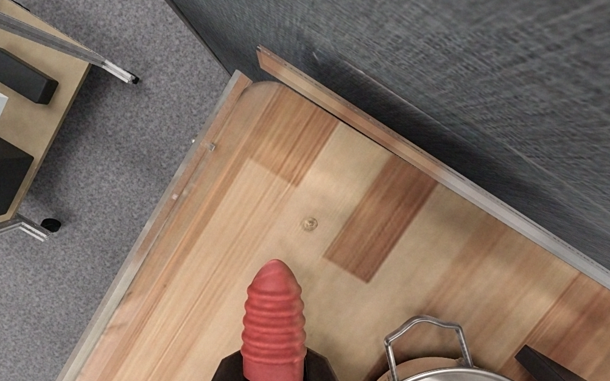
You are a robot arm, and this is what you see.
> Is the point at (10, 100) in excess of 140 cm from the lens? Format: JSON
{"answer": false}
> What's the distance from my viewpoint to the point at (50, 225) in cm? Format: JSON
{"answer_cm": 68.1}
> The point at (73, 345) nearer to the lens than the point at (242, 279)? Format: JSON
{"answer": false}
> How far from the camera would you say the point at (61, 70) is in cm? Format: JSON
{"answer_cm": 57.2}
